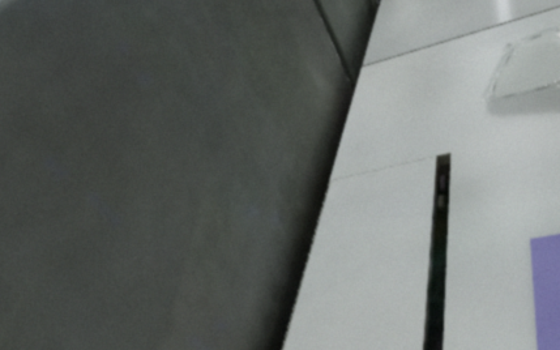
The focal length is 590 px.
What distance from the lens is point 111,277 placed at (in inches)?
18.71

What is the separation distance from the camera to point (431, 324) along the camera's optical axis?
686mm

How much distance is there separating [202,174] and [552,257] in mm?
354

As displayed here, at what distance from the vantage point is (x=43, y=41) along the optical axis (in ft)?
1.552

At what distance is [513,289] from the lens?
0.537m

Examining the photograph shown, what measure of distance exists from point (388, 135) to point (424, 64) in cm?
19.5

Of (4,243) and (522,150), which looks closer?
(4,243)

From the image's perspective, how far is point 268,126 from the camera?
767 millimetres

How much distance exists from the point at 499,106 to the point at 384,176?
7.31 inches

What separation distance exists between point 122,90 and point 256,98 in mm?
244

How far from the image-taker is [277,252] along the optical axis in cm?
71.5

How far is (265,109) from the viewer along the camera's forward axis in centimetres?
77.1

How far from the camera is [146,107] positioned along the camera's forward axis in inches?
22.12

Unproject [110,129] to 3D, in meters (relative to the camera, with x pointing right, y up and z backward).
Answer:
(-0.139, 0.037, -0.513)

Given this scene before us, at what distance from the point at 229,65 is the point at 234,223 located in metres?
0.193

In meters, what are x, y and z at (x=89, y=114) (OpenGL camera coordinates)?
(-0.151, 0.048, -0.496)

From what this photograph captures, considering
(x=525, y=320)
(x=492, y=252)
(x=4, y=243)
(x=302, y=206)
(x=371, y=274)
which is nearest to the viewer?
(x=4, y=243)

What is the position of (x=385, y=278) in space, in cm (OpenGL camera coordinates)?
(11.4, -11.2, -62.7)

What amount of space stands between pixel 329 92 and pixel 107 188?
0.563 m

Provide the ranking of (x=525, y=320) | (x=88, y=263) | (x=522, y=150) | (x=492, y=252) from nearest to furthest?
1. (x=88, y=263)
2. (x=525, y=320)
3. (x=492, y=252)
4. (x=522, y=150)

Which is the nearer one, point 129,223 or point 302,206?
point 129,223

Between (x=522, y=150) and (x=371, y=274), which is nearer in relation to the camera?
(x=371, y=274)

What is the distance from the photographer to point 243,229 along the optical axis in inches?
25.97
